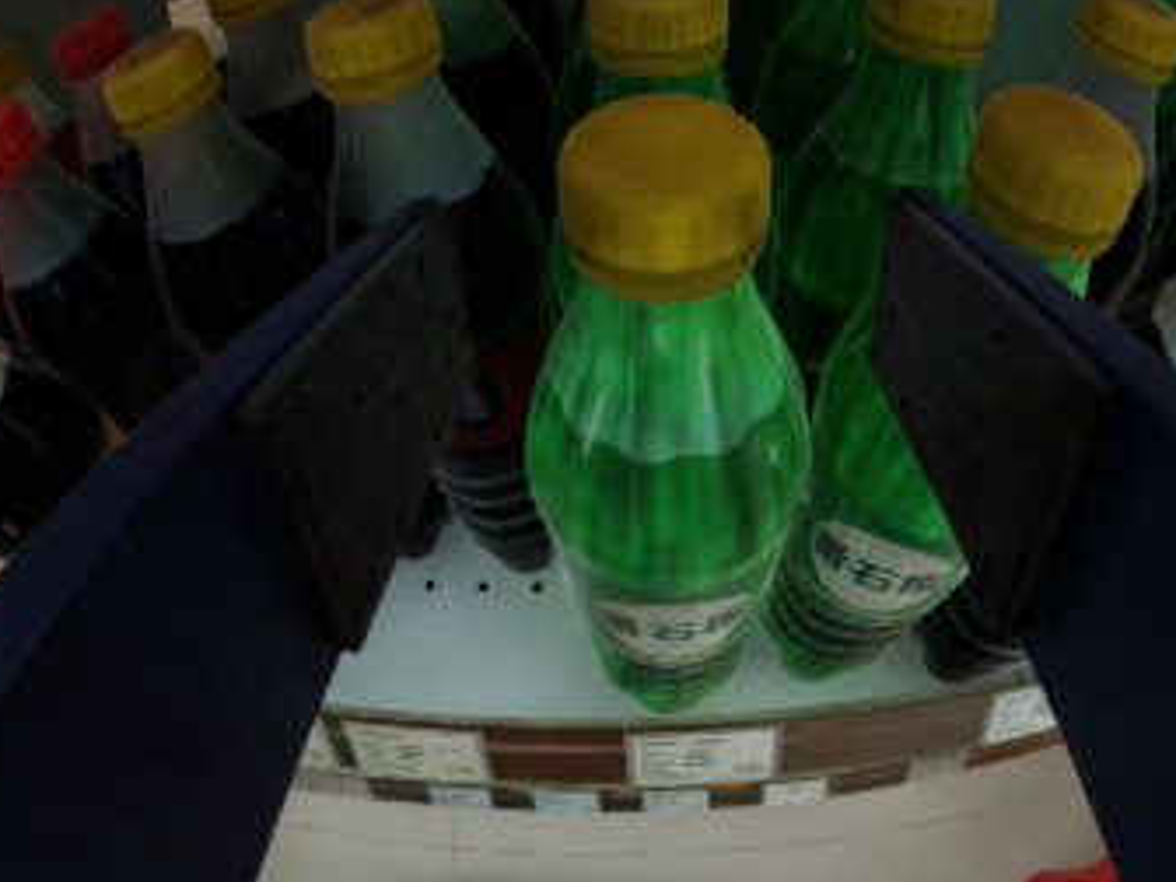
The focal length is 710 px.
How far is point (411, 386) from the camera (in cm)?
7.1
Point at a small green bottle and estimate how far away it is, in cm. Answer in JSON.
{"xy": [666, 484], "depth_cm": 11.5}
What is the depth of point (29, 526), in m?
0.131
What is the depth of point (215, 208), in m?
0.153
